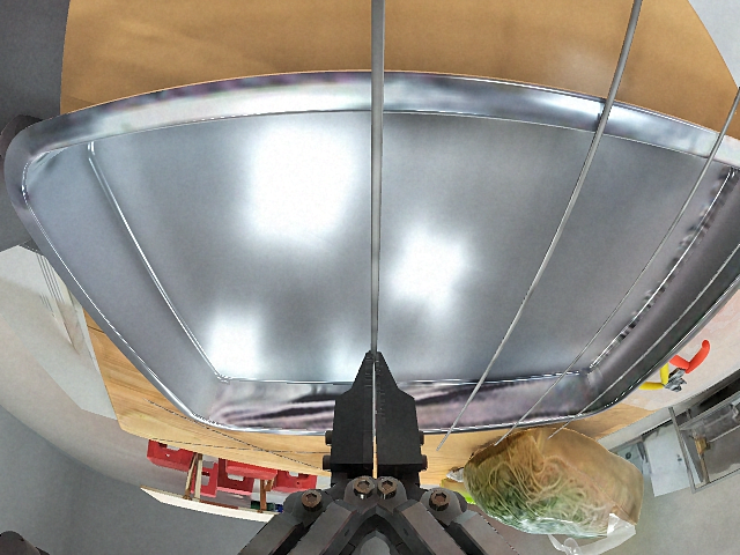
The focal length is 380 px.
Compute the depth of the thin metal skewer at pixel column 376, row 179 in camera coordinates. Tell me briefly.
Approximately 8.5 cm.

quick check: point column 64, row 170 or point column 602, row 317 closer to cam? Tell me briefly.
Should be point column 64, row 170.

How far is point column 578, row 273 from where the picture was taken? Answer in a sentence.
That's 20.9 cm.

